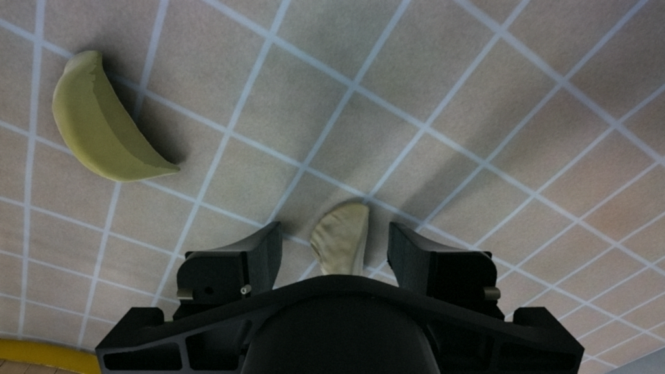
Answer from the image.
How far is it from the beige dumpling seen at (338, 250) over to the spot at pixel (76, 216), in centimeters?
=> Roughly 14.6cm
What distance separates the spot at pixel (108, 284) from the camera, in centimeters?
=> Roughly 20.8cm
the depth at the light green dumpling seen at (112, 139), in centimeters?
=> Roughly 12.7cm
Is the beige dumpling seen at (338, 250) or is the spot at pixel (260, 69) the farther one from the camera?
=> The beige dumpling seen at (338, 250)
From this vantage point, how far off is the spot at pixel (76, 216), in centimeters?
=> Roughly 17.5cm
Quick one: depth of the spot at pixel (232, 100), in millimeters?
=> Roughly 139mm
